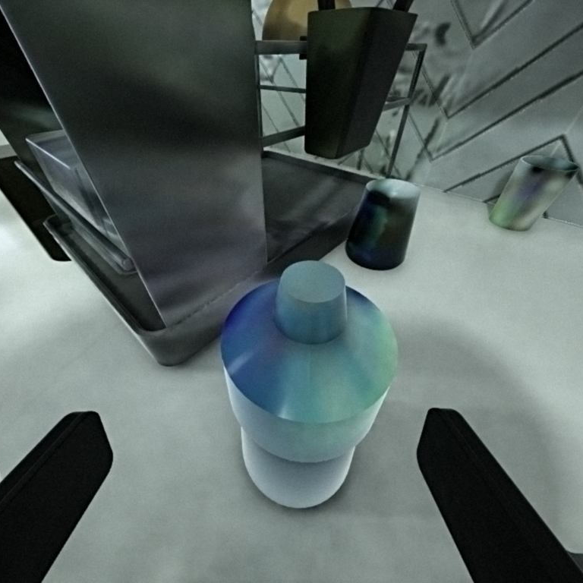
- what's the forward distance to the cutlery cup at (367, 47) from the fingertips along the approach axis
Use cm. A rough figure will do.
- Approximately 12 centimetres
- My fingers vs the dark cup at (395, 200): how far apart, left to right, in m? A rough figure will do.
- Right 0.12 metres
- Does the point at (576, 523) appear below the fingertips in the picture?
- Yes
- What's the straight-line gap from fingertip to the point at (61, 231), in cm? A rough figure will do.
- Approximately 37 centimetres
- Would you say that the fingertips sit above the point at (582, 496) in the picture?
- Yes
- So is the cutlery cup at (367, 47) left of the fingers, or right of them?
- Right
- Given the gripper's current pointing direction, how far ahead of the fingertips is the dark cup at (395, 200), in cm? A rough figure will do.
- Approximately 21 centimetres
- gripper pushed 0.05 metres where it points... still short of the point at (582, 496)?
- No
